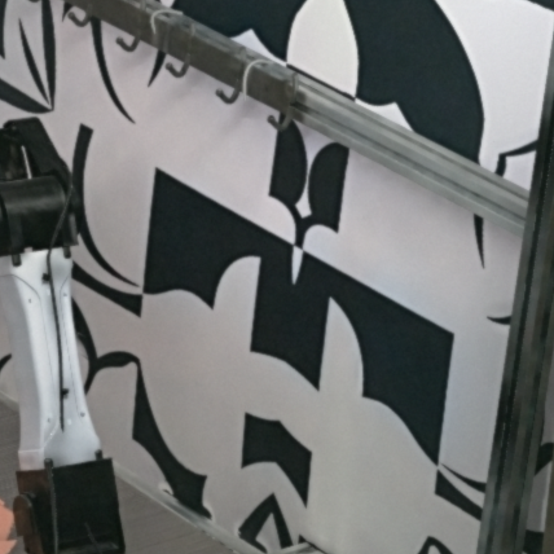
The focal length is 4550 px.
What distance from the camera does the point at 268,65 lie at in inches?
166.17

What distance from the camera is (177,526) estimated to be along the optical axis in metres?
4.353

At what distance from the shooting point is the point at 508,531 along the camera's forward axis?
4056 mm

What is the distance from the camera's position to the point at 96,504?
13.333 ft

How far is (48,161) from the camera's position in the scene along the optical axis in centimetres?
409.2

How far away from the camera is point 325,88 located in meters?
4.176

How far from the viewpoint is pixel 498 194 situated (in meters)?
3.984
